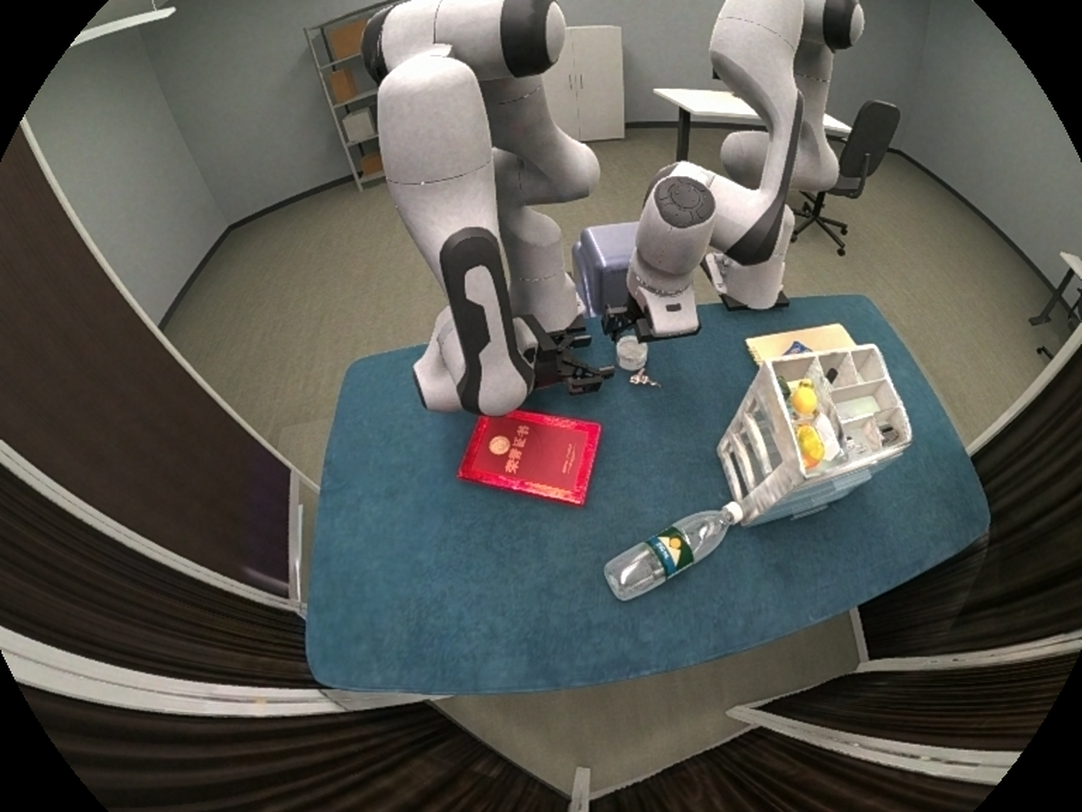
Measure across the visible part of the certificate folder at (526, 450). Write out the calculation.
Real size ≈ 21.5 cm
Endpoints: (472, 438), (591, 466)
Size in the image = √((591 − 472)² + (466 − 438)²) = 122 px
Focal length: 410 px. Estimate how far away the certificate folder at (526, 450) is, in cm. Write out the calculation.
Distance from the camera = focal length × real size / size in the image = 410 × 21.5 / 122 = 72.3 cm
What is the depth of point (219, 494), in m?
0.845
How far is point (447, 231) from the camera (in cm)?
35.2
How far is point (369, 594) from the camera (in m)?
0.576
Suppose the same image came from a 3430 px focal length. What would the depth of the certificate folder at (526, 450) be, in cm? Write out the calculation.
Distance from the camera = focal length × real size / size in the image = 3430 × 21.5 / 122 = 604.5 cm
